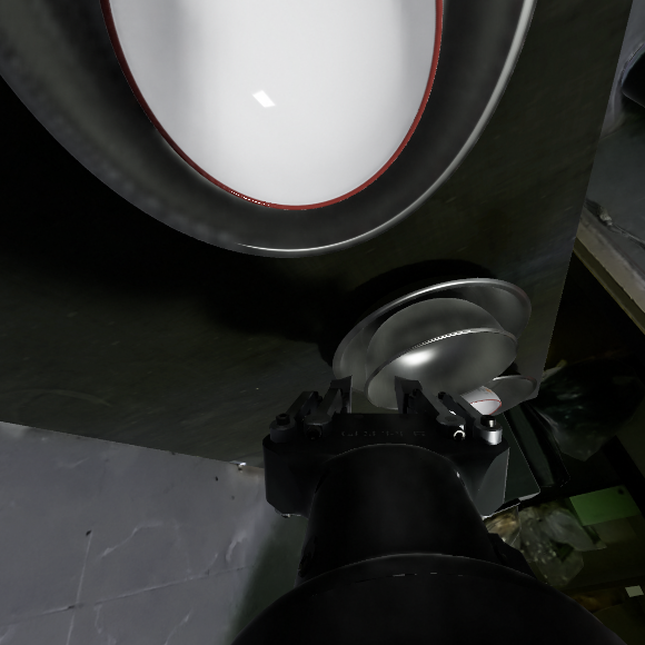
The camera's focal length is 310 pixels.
<question>What move in the gripper's own frame would carry the fingertips to the spot at (513, 344)? Answer in centimeters.</question>
<answer>10.5 to the right, 2.5 up, 0.5 forward</answer>
<question>lateral offset of the spot at (518, 306) from the gripper fingers? Answer in centimeters.</question>
<answer>11.2 to the right</answer>
<question>to point at the spot at (512, 399) how must the gripper move in left right and up down
Answer in centimeters.</question>
<answer>20.8 to the right, 9.5 down</answer>
<question>Please estimate how far the spot at (512, 399) lies ahead of the gripper tips along its pointing axis. Answer in centimeters. Digits only.</question>
<answer>20.2</answer>
<question>3 cm forward along the gripper axis — would that still leave it short of the spot at (518, 306)?</question>
<answer>No</answer>
